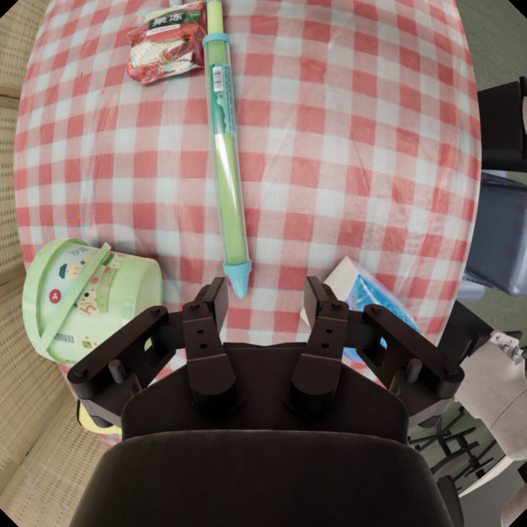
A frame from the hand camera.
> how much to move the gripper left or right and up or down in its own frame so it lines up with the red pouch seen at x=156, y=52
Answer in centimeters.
The alignment correction needed for the red pouch seen at x=156, y=52 in the end effector's frame is 11.4 cm left and 22.0 cm up.
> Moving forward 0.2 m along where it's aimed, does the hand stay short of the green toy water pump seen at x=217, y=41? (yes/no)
no
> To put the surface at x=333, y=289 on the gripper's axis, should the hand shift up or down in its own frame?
For pointing at the surface at x=333, y=289, the required vertical shift in the tool frame is down.
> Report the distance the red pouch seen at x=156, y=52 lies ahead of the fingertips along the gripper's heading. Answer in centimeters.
9.4 cm.
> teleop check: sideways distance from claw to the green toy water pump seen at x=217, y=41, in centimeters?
For the green toy water pump seen at x=217, y=41: 5.0 cm left.
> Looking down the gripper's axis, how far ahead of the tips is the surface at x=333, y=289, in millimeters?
99 mm ahead.
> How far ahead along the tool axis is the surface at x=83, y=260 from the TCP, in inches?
1.7 in or so.
